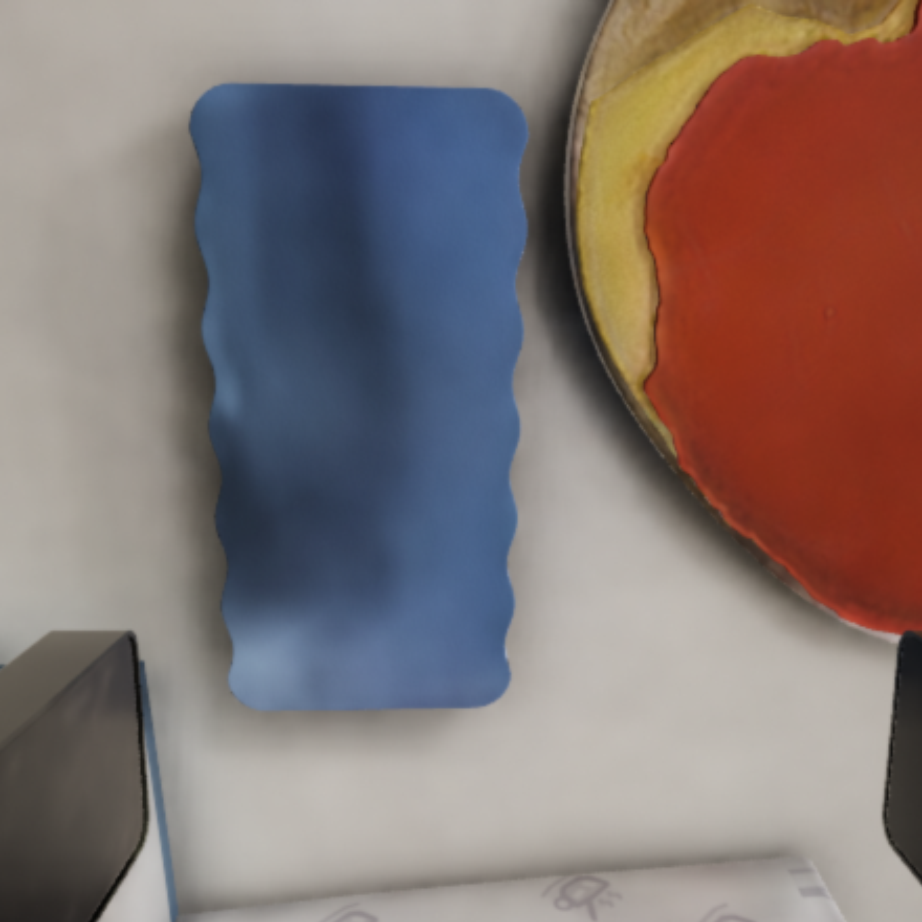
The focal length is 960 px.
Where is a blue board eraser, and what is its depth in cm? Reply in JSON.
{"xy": [390, 198], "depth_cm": 14.9}
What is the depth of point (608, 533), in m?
0.191
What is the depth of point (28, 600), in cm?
18.9
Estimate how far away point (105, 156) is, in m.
0.164
